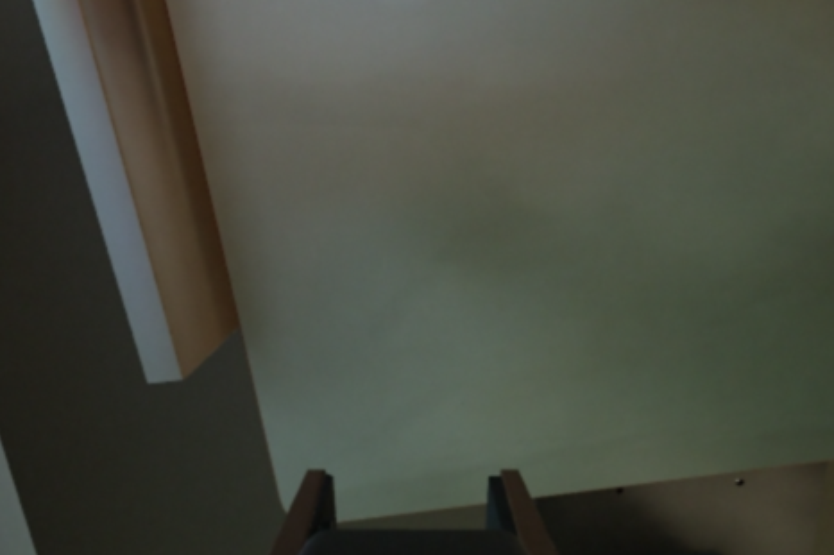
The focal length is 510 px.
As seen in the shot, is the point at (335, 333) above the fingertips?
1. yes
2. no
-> 1
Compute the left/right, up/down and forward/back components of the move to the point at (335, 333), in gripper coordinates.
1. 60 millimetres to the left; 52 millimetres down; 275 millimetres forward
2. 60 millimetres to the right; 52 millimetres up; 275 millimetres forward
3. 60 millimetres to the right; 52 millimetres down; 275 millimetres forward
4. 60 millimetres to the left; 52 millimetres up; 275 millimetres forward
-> 1
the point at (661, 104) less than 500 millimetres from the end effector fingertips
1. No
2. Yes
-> 2
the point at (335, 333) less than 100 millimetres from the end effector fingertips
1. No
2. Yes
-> 1
